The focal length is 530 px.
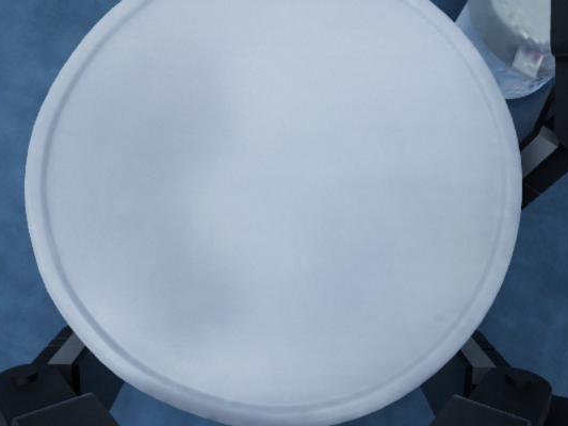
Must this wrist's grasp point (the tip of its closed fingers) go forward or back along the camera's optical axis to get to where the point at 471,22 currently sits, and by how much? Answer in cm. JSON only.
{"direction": "forward", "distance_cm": 5.3}

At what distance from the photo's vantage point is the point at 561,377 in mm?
206

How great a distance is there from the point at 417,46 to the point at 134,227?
0.230 ft

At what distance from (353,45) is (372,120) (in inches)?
0.67

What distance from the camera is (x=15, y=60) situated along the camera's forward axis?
22.9cm

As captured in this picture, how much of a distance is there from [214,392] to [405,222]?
5.0 centimetres

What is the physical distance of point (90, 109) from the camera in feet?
0.358

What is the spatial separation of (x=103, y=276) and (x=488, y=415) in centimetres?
7.3

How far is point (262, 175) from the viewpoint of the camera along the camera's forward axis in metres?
0.107

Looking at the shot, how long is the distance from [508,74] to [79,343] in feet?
0.597

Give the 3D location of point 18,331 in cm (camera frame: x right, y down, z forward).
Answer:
(-10.3, 4.6, 20.5)

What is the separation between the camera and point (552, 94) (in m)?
0.128

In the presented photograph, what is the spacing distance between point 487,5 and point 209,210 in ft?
0.458

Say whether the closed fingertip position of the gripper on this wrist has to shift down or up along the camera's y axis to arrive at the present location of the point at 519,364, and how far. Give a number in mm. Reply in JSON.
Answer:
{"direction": "down", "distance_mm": 26}

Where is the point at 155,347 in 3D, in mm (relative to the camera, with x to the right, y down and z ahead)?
(-25, 26, 101)

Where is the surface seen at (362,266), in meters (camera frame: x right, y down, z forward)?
(0.016, 0.011, 0.105)

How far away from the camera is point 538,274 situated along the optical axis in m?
0.214

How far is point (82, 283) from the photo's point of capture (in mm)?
103

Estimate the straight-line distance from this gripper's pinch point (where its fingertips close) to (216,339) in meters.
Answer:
0.053

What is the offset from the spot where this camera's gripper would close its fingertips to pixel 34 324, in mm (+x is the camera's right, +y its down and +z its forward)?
(-94, 10, 52)

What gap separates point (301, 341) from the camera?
0.336 ft

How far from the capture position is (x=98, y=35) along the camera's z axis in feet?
0.364
